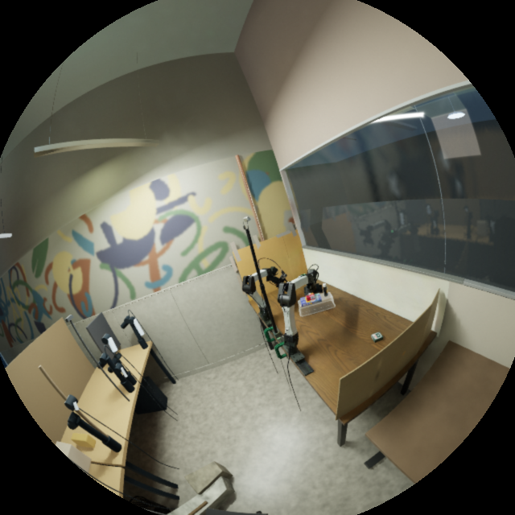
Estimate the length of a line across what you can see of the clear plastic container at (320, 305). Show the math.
True span ≈ 30.2 cm
Opposite edges: (298, 309), (333, 299)
Span in the image = √((333 − 298)² + (309 − 299)²) = 36 px
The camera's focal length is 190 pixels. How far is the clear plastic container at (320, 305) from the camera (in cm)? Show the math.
Depth = focal length × true span ÷ span in the image = 190 × 30.2 ÷ 36 = 159.4 cm
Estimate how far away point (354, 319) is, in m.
1.24
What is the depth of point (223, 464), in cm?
85.3
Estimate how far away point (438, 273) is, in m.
0.71
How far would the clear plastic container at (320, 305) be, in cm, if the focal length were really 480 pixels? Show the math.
Depth = focal length × true span ÷ span in the image = 480 × 30.2 ÷ 36 = 402.7 cm
